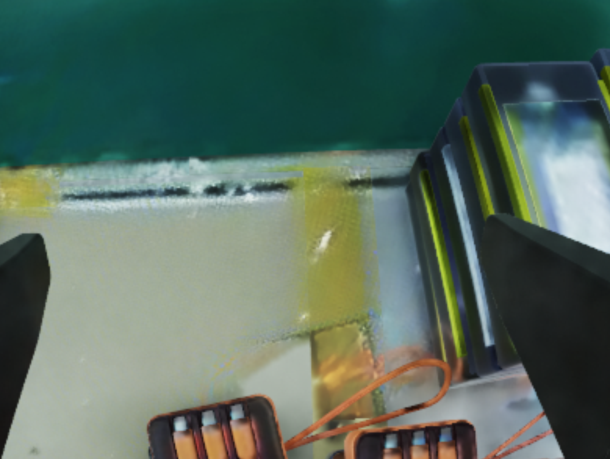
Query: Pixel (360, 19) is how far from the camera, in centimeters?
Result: ~47.6 cm
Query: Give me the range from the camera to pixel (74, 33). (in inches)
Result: ~17.9 in
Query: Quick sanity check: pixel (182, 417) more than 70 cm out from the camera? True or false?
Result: false
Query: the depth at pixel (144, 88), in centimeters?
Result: ~43.9 cm
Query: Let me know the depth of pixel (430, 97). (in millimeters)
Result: ~451 mm
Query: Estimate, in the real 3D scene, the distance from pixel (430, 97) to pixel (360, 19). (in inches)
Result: ~3.6 in
